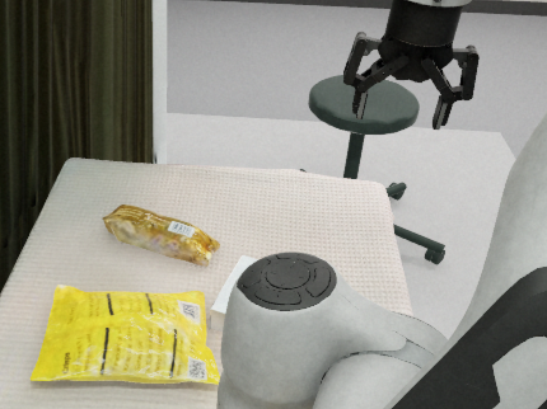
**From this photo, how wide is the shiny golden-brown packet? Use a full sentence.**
The true width of the shiny golden-brown packet is 6.1 cm.

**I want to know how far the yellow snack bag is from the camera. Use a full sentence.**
In camera coordinates, the yellow snack bag has a depth of 89.9 cm.

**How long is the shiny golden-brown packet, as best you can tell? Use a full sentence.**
From one end to the other, the shiny golden-brown packet is roughly 19.1 cm.

